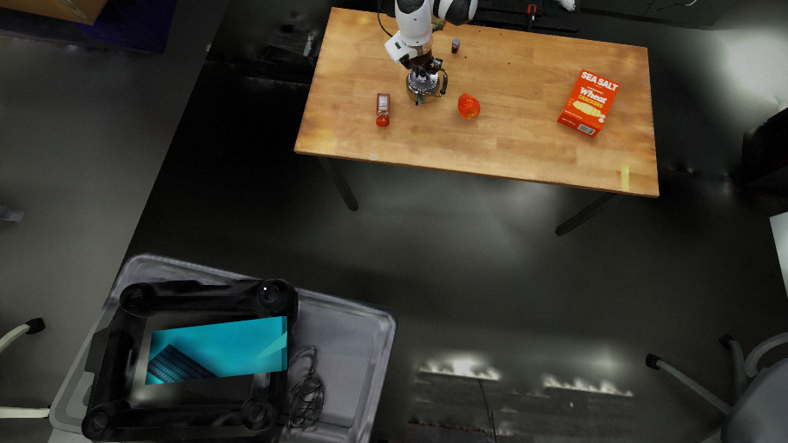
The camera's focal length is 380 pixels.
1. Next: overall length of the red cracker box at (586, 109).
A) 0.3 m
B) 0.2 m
B
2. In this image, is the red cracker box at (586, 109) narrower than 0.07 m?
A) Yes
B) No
B
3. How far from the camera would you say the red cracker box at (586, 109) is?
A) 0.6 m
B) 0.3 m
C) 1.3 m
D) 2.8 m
C
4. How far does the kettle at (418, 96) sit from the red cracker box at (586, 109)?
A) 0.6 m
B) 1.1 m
A
